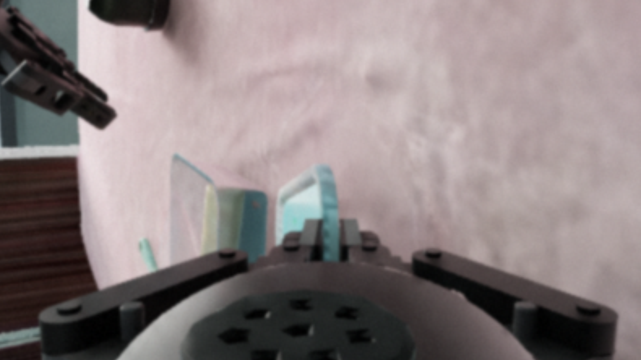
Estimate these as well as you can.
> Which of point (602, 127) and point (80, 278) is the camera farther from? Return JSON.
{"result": "point (80, 278)"}
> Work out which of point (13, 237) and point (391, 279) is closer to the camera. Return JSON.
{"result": "point (391, 279)"}
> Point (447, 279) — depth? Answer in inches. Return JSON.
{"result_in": 5.9}
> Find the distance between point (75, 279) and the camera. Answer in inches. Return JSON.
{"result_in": 51.6}
